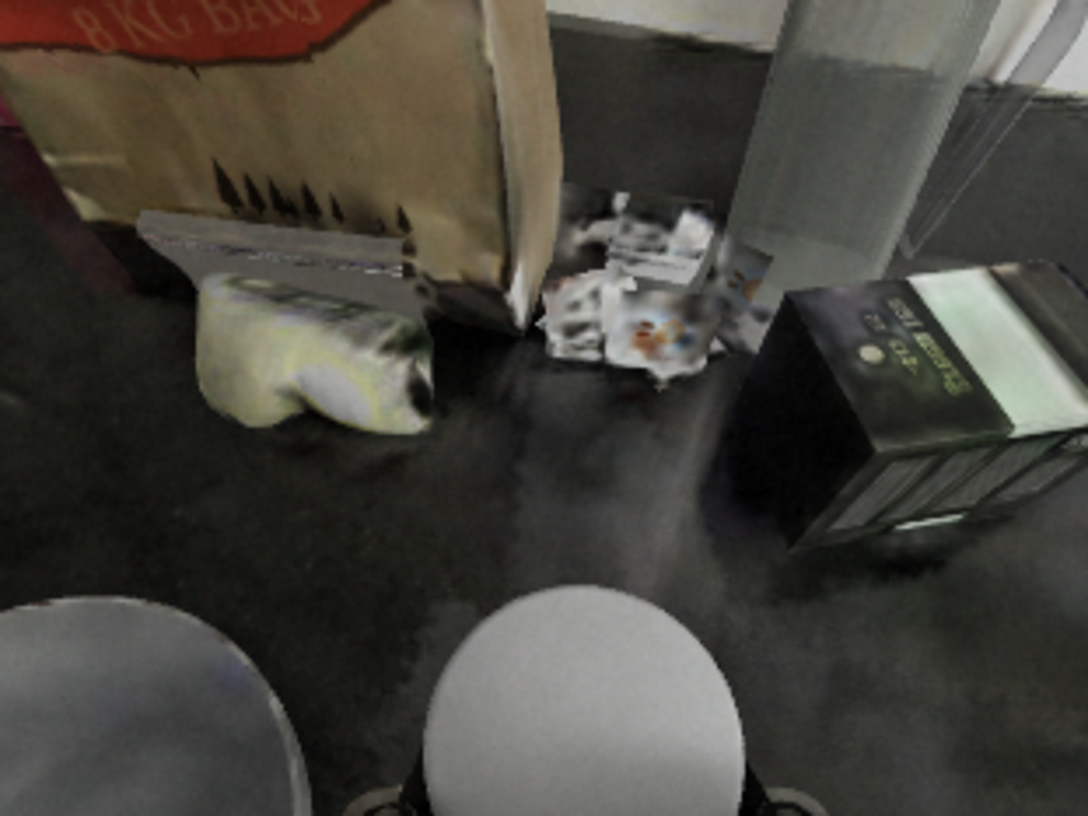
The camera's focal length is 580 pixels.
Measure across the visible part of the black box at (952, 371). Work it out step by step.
True size: about 11.9 cm
Edge pixels: (936, 273), (977, 517)
Size in pixels = sqrt((977 - 936)^2 + (517 - 273)^2) = 247 px
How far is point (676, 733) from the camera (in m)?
0.122
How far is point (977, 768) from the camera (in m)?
0.240
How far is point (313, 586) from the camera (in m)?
0.276
